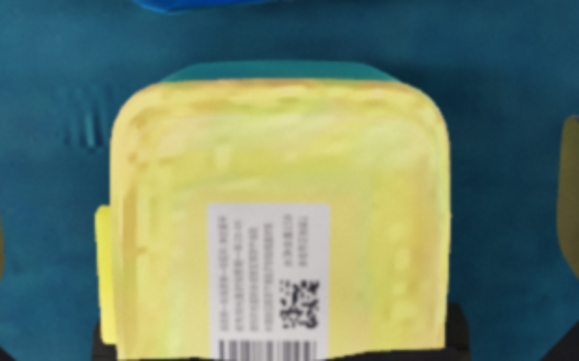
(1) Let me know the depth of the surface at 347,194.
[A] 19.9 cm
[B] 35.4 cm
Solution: [A]
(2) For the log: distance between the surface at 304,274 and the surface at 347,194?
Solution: 2.0 cm
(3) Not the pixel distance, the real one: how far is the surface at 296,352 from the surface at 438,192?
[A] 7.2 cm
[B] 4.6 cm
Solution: [B]
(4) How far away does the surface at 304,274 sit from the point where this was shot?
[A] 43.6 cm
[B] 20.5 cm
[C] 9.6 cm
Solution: [B]
